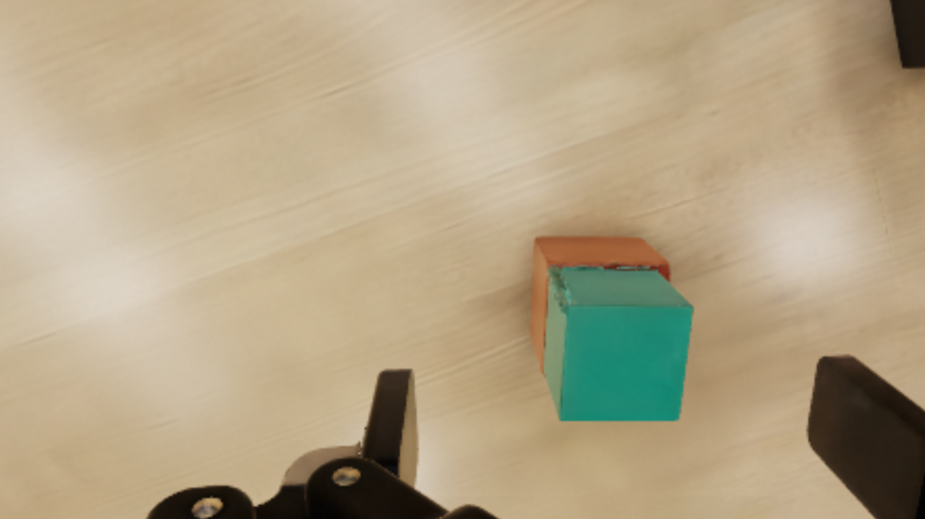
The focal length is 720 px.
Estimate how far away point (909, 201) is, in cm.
34.2
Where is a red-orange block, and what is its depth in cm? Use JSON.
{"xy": [576, 255], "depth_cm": 30.1}
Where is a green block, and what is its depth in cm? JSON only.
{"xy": [607, 359], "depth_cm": 25.3}
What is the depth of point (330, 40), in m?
0.306
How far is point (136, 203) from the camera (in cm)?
32.1
